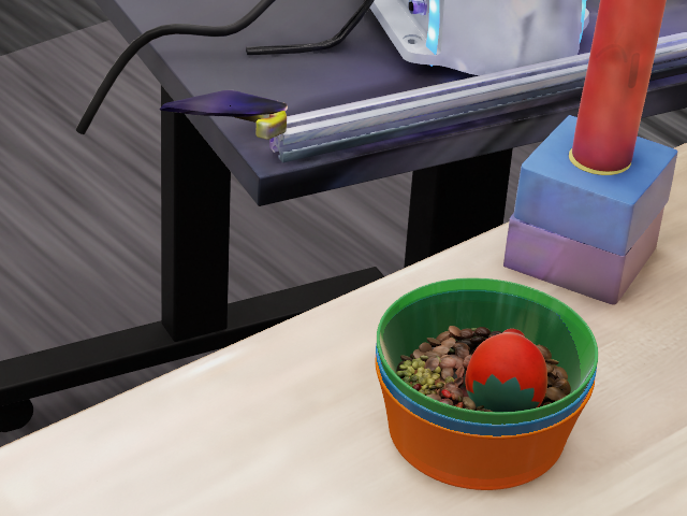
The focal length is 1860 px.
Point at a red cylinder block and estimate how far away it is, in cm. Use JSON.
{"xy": [616, 105], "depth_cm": 110.2}
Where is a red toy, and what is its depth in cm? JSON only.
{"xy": [516, 378], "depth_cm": 98.6}
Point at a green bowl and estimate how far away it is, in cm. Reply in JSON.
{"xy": [538, 325], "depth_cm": 104.7}
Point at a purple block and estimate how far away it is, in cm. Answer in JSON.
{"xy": [534, 259], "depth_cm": 115.8}
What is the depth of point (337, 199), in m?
2.994
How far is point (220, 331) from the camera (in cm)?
256.2
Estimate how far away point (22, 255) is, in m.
2.827
